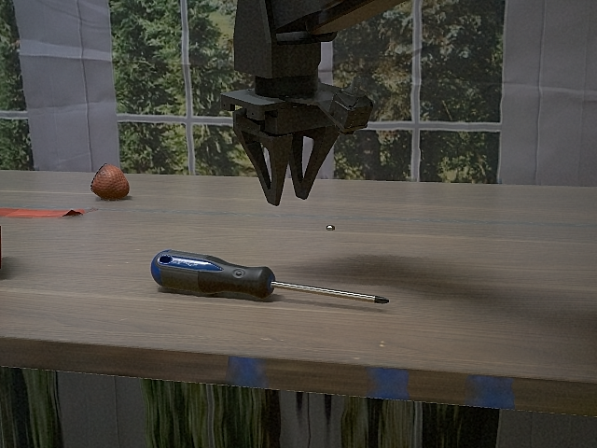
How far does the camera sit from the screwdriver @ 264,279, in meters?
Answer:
0.8 metres
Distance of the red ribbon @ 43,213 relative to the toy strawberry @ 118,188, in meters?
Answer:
0.1 metres
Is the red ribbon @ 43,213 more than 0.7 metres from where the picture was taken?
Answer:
yes
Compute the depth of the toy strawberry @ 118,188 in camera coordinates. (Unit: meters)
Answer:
1.3 metres
